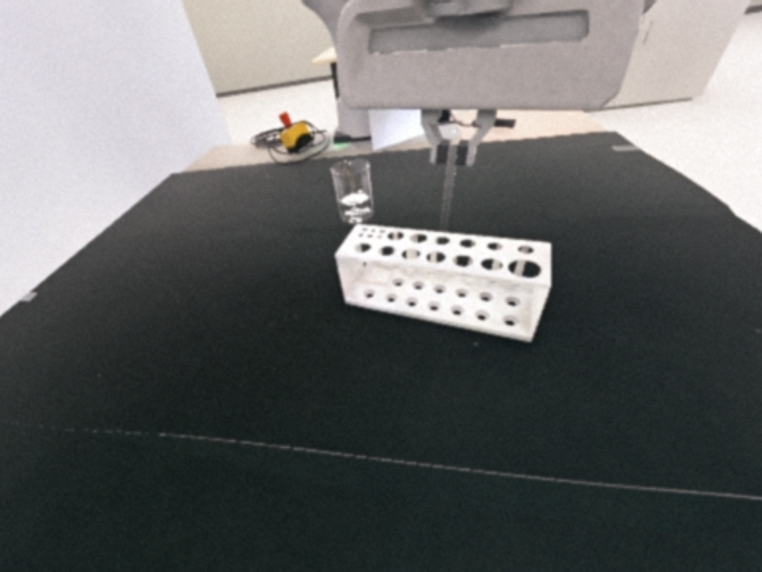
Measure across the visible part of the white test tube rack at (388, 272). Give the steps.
Real span ≈ 24.0 cm
Opposite edges: (340, 272), (547, 292)
Span in pixels = √((547 − 340)² + (292 − 272)²) = 208 px
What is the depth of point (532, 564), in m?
0.227
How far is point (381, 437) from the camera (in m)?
0.308
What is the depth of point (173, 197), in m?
0.857
